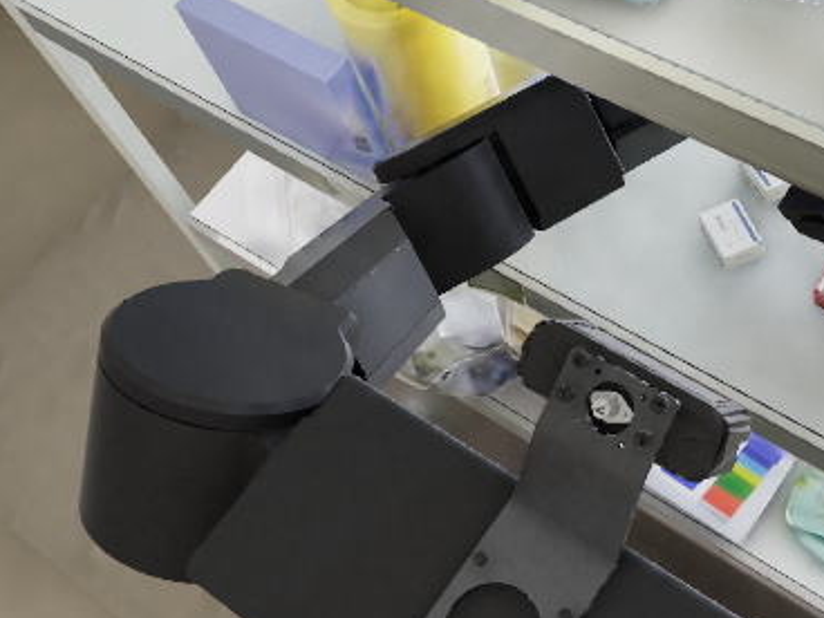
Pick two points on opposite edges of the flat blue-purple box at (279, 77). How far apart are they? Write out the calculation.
True size ≈ 22.0 cm
Edges: (185, 26), (382, 133)
Apparent size = √((382 - 185)² + (133 - 26)²) = 224 px
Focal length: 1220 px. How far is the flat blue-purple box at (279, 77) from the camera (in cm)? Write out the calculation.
Depth = focal length · true size / apparent size = 1220 · 22.0 / 224 = 119.8 cm
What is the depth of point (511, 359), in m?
1.581
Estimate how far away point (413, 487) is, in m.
0.520
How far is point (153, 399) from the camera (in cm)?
54.2
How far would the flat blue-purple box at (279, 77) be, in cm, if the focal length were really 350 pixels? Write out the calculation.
Depth = focal length · true size / apparent size = 350 · 22.0 / 224 = 34.4 cm
